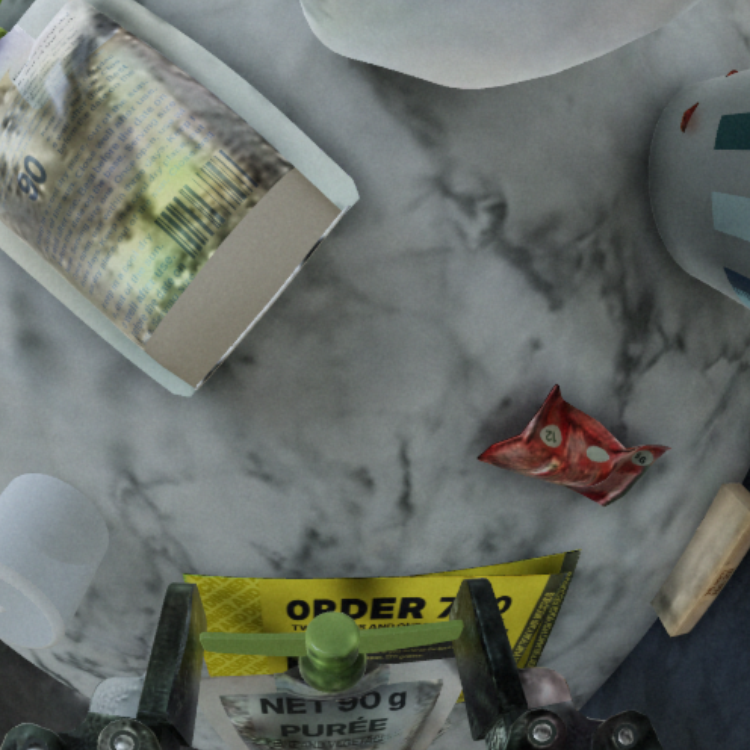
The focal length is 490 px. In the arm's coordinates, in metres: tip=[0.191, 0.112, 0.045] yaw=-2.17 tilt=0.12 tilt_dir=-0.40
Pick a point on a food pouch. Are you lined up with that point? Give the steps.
Food pouch: at (73, 171)
Going straight down, the gripper lands at: (328, 493)
Gap right in the image ≈ -0.059 m
Gap up in the image ≈ 0.102 m
Image right, in the arm's axes = (cos(yaw), sin(yaw)) = (cos(-2.17), sin(-2.17)) = (-0.564, -0.826)
Image up, in the arm's axes = (-sin(yaw), cos(yaw)) = (0.826, -0.564)
Move = gap right × image right + gap up × image up = -0.059 × (-0.564, -0.826) + 0.102 × (0.826, -0.564) = (0.118, -0.009) m
New position = tip + move = (0.191, 0.112) + (0.118, -0.009) = (0.309, 0.103) m
Length of the move = √(0.118² + (-0.009)²) = 0.118 m
Lined up (within 0.02 m)? 0.118 ≥ 0.02, so no
